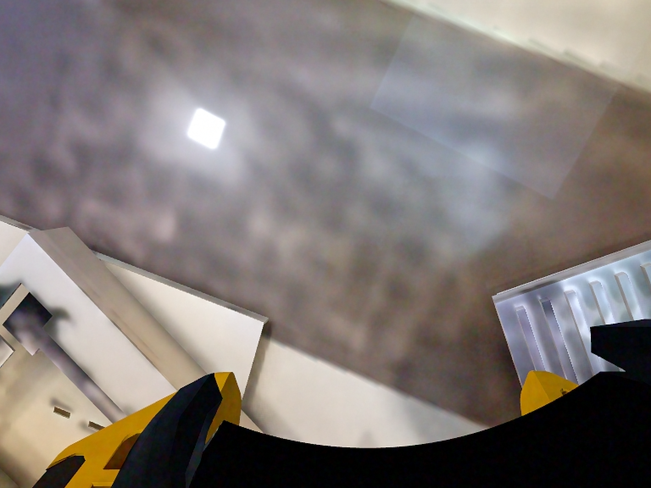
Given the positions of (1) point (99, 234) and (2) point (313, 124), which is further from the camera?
(1) point (99, 234)

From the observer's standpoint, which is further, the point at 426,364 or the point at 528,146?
the point at 426,364

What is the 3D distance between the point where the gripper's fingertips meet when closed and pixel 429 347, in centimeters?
9.1

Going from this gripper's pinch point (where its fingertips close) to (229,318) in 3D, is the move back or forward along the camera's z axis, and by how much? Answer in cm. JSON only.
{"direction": "forward", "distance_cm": 9.6}

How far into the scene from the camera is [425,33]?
178 millimetres

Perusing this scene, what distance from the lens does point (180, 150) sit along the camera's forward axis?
209 mm

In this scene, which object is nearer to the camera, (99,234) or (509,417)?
(509,417)

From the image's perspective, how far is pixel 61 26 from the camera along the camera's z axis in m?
0.211

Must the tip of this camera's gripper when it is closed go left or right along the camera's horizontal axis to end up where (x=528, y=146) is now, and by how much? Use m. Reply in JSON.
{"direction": "right", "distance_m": 0.068}

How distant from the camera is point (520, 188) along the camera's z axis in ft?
0.588

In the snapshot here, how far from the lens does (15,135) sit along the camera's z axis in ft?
0.738

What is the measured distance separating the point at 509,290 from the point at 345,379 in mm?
84

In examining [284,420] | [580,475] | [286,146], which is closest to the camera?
[580,475]

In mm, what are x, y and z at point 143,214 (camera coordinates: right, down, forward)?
(-83, -13, 218)

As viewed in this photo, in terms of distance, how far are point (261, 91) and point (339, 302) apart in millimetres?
97

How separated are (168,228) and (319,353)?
0.296 feet

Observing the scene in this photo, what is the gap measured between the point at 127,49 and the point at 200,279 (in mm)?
105

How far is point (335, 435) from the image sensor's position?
0.215 m

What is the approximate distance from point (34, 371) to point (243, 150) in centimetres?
15.2

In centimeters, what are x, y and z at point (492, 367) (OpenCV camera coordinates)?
(7.4, 5.4, 19.3)

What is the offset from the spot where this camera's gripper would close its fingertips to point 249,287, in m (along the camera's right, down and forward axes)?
(-0.048, -0.014, 0.099)

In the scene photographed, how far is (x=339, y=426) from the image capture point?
0.701ft

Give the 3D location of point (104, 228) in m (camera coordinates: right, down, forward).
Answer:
(-0.102, -0.007, 0.223)

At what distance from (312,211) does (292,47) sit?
0.224 feet

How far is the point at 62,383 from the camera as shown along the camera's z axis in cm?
23.4

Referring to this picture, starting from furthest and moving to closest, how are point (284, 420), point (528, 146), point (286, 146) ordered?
1. point (284, 420)
2. point (286, 146)
3. point (528, 146)

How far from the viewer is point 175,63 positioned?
203 mm
